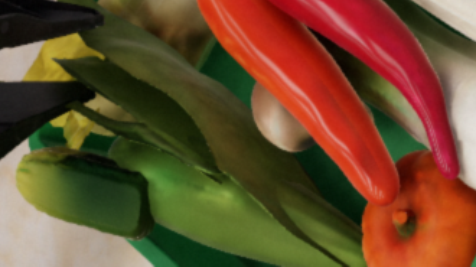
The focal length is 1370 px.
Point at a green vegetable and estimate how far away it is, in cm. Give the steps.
Location: (195, 130)
Opposite edges: (131, 239), (226, 87)
Size in the image = √((226 - 131)² + (239 - 87)²) = 179 px
True size ≈ 10.1 cm
Depth = focal length · true size / size in the image = 1370 · 10.1 / 179 = 77.3 cm
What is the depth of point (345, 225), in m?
0.717
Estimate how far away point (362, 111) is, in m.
0.667
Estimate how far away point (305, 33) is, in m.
0.702
